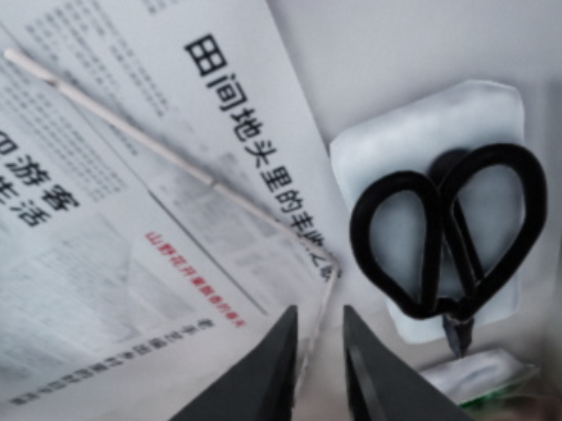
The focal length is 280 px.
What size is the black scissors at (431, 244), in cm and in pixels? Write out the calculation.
Real span ≈ 8.7 cm
Edge pixels: (394, 304), (496, 142)
Span in the image = √((496 − 394)² + (304 − 142)²) = 191 px
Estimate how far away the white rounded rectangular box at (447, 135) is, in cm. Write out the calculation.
Real span ≈ 7.5 cm
Edge pixels: (337, 180), (522, 106)
Span in the image = √((522 − 337)² + (180 − 106)²) = 199 px
Distance = focal length × real span ÷ span in the image = 280 × 7.5 ÷ 199 = 10.6 cm
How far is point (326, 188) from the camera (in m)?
0.140
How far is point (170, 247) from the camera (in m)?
0.151
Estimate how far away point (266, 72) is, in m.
0.110
